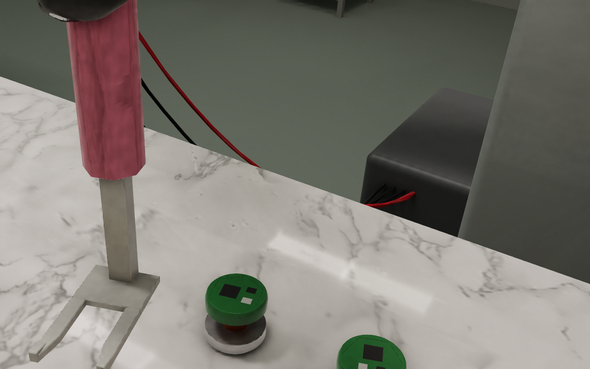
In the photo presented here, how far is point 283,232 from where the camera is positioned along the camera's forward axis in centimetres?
40.7

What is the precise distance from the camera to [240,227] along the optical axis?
1.339 ft

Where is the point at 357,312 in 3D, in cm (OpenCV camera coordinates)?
(3.5, 7.2, 34.8)

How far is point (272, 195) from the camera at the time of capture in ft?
1.455

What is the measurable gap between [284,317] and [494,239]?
26.7cm

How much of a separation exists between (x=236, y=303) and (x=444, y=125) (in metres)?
0.536

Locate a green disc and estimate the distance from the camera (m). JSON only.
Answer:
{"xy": [243, 295], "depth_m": 0.311}

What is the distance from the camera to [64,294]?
0.342 metres

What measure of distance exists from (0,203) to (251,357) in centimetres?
21.2

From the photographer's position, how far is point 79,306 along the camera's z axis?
8.59 inches

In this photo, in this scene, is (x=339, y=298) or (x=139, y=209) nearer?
(x=339, y=298)

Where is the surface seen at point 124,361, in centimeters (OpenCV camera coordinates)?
(-8.4, 8.7, 30.5)

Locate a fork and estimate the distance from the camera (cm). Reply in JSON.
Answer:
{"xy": [112, 125], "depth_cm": 19.1}

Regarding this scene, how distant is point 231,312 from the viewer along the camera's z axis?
0.300m

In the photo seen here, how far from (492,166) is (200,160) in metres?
0.237

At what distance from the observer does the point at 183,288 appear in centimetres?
35.3

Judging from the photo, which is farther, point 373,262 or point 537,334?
point 373,262

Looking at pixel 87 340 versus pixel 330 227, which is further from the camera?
pixel 330 227

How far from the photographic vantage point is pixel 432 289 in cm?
36.9
